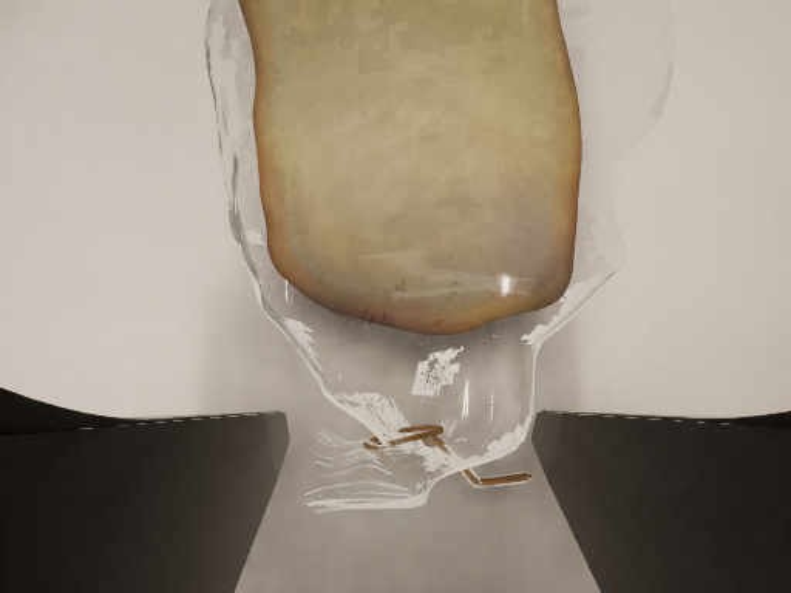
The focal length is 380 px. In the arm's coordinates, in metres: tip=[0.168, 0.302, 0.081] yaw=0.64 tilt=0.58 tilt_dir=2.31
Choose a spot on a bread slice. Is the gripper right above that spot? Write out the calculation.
Bread slice: at (427, 254)
Going straight down, the gripper lands at: (412, 413)
Gap right in the image ≈ 0.006 m
Gap up in the image ≈ 0.049 m
Image right, in the arm's axes = (cos(yaw), sin(yaw)) = (cos(0.64), sin(0.64)) = (0.802, 0.597)
Image up, in the arm's axes = (-sin(yaw), cos(yaw)) = (-0.597, 0.802)
Move = gap right * image right + gap up * image up = 0.006 * (0.802, 0.597) + 0.049 * (-0.597, 0.802) = (-0.024, 0.043) m
Target = tip + move = (0.168, 0.302) + (-0.024, 0.043) = (0.144, 0.345) m
Distance to move = sqrt((-0.024)^2 + 0.043^2) = 0.049 m
Lined up (within 0.02 m)? 0.049 >= 0.02, so no
